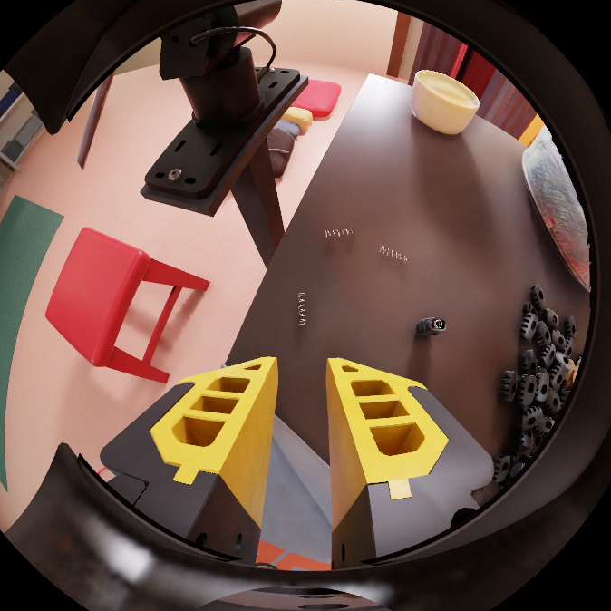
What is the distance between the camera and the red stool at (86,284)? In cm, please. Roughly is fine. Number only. 37
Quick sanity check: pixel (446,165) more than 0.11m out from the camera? Yep.
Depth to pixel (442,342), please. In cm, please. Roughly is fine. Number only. 15
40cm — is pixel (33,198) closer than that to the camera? Nope.
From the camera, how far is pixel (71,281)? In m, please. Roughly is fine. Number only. 0.37
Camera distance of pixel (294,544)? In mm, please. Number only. 117
